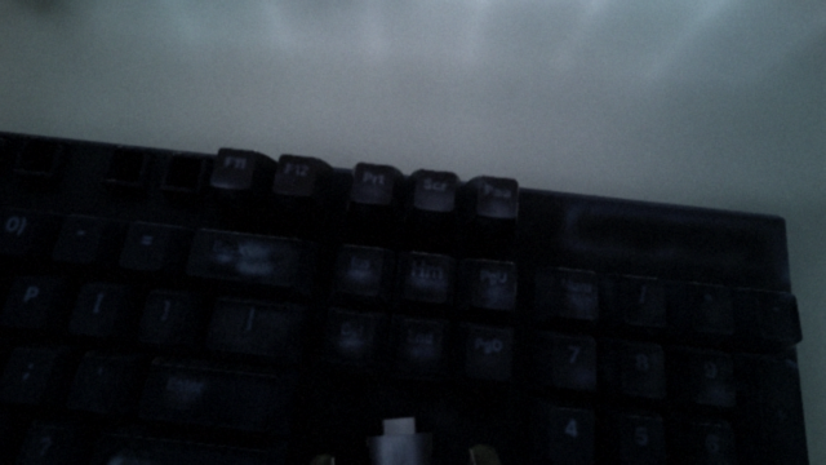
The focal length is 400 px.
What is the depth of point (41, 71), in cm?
16.3
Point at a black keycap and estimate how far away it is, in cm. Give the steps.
Location: (245, 173)
Endpoints: (237, 207), (247, 150)
Apparent size = √((247 − 237)² + (207 − 150)²) = 58 px
True size ≈ 1.9 cm
Distance = focal length × true size ÷ apparent size = 400 × 1.9 ÷ 58 = 13.1 cm
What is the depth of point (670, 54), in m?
0.17
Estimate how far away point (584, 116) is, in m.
0.16
